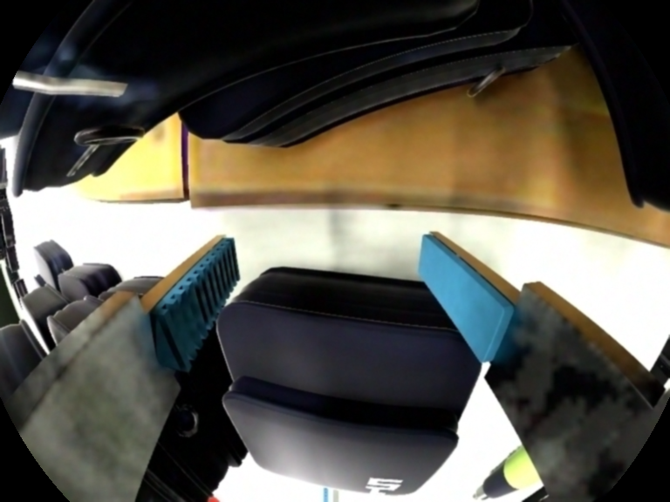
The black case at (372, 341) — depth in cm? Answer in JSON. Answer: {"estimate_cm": 10}
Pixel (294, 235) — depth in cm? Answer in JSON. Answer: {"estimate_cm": 15}
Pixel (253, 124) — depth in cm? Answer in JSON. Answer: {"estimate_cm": 7}
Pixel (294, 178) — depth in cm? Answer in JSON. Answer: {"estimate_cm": 13}
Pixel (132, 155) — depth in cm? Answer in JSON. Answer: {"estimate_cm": 15}
